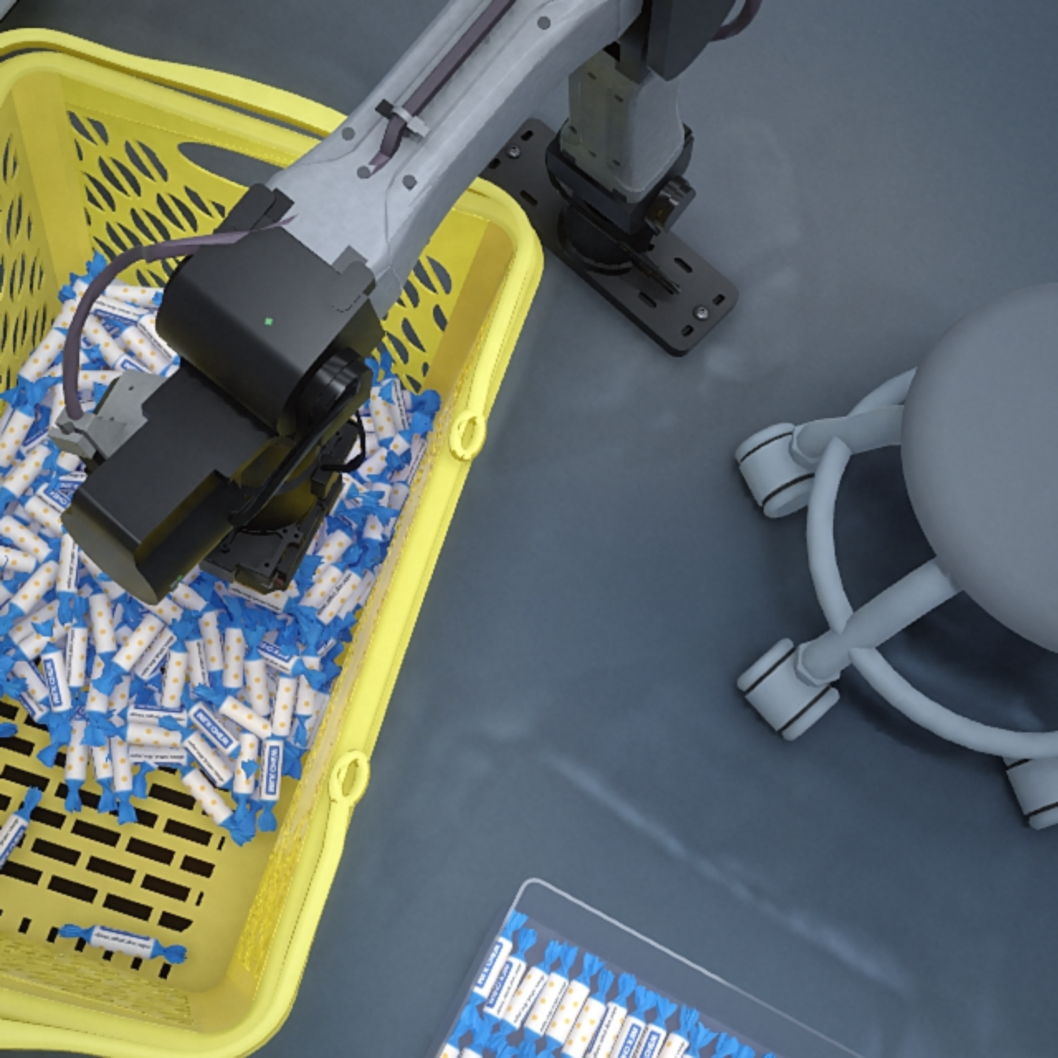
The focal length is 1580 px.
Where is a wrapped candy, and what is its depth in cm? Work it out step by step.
Pixel: (126, 946)
Opposite edges: (61, 927), (183, 956)
Size in pixels = sqrt((183 - 61)^2 + (956 - 927)^2) = 125 px
Actual size: about 7.0 cm
Distance from the camera = focal length * actual size / size in pixels = 1580 * 7.0 / 125 = 88.5 cm
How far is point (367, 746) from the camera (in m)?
0.736
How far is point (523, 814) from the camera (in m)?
0.957
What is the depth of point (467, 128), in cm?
63.5
